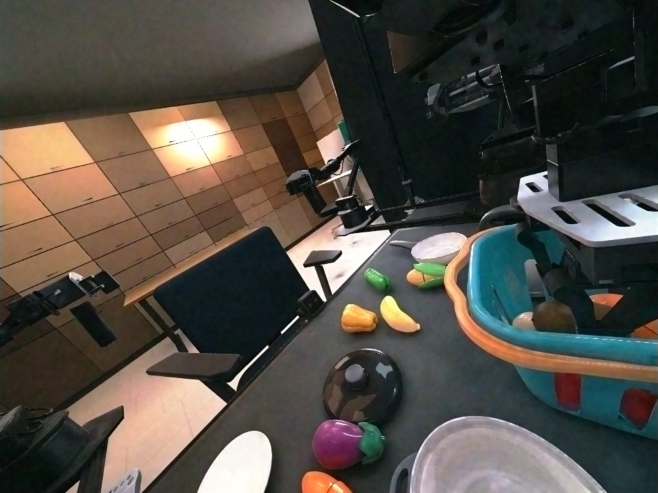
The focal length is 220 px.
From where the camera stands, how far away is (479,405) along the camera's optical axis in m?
0.233

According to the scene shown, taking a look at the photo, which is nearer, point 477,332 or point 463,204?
point 477,332

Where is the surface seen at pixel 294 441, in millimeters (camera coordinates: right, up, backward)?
(-44, -249, -281)

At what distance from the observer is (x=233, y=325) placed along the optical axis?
0.878m

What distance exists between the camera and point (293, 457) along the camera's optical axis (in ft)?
0.869

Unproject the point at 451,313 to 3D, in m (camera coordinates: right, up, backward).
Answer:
(0.197, -0.108, -0.353)

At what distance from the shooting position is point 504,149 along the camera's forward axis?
0.497m

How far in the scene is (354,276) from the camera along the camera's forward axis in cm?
59.6

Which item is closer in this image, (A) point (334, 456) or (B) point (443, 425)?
(B) point (443, 425)

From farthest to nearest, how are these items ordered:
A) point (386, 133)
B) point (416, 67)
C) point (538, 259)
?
point (386, 133), point (538, 259), point (416, 67)

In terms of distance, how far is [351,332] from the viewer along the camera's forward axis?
0.409 m

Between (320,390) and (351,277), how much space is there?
1.008 feet

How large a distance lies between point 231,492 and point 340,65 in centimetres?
108.2

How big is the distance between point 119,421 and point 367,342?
0.506m

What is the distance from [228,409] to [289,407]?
0.127m

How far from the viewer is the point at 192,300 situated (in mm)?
807

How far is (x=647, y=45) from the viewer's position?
11.4 centimetres
